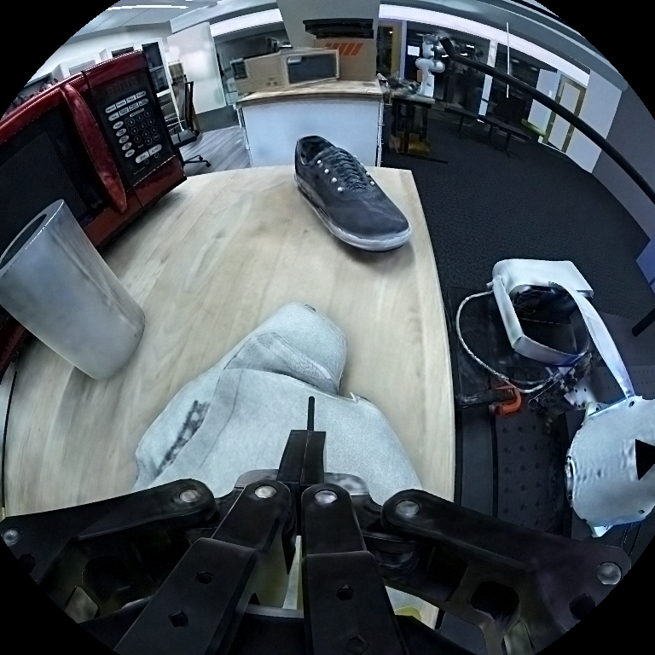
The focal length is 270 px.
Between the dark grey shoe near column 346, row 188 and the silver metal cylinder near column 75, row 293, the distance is 27.6 cm.
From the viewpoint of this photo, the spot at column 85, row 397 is 19.3 cm away.
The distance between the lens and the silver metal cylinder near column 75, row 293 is 14.2 cm.
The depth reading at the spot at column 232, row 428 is 15.1 cm.
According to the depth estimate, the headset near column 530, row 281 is 28.8 cm from the camera.
